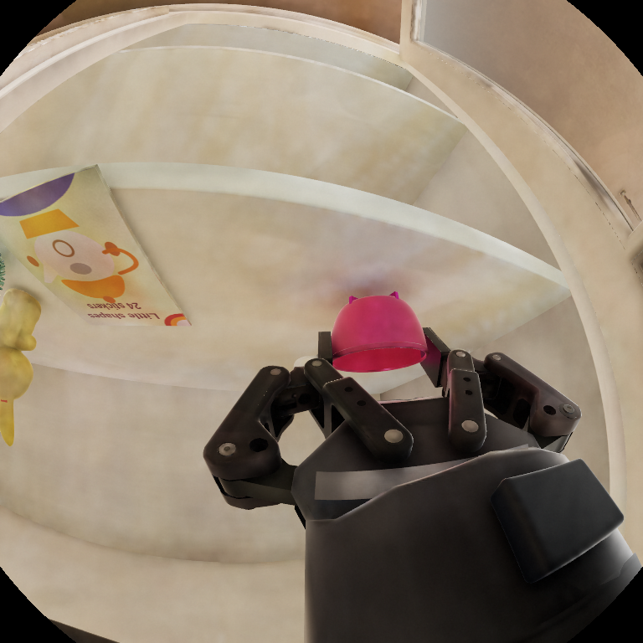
1. What distance separates the sticker book at (69, 238) from the camera in mm? Leave out the unit.
98
2. Find the depth of the pink cup at (372, 330). I need it in mm. Leave out the unit.
135
3. Could you estimate how far the surface at (360, 345) is from the camera in mm? Leave out the unit.
134
